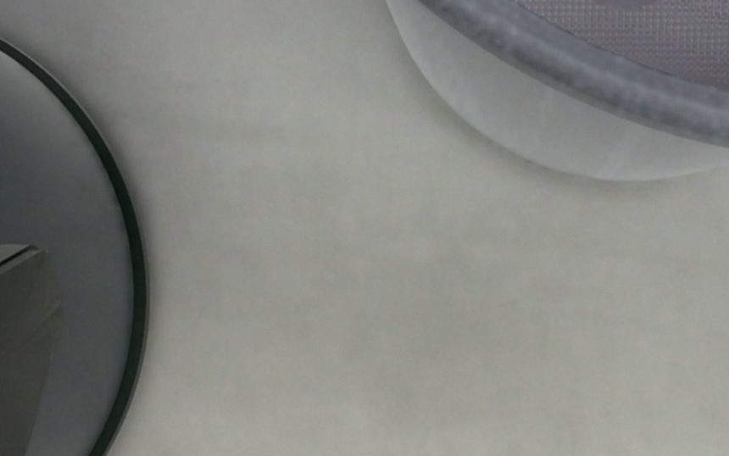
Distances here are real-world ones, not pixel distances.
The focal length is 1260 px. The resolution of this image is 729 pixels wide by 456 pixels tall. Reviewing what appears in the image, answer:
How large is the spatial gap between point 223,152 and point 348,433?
0.396 feet

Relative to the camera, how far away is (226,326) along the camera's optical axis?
1.627ft

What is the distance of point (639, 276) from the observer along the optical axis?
0.49m

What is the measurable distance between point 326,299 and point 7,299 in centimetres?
35.5

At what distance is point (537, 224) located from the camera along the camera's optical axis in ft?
1.62

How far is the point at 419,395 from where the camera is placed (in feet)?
1.61

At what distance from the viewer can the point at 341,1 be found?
19.86 inches

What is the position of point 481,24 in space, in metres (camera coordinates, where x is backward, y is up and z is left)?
(-0.222, 0.036, -0.021)

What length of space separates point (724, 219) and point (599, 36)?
0.286 ft

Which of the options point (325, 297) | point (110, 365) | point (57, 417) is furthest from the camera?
point (325, 297)

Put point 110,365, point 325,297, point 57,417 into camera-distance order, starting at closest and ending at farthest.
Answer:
point 57,417 → point 110,365 → point 325,297

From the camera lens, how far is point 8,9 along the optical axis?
1.674 ft

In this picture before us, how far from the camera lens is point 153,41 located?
50.7 cm

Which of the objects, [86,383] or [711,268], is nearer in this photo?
[86,383]

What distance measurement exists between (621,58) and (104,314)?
0.894 ft

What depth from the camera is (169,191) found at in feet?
1.65

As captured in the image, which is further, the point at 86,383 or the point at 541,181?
the point at 541,181

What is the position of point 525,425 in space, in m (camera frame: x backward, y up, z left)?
(-0.487, -0.077, -0.063)

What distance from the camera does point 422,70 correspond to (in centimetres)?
47.8

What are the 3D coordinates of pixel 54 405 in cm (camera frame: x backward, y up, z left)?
(-40.9, -5.7, 9.9)

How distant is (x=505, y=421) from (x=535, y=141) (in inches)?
5.11

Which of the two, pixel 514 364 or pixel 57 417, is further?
pixel 514 364

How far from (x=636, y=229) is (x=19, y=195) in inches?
9.45
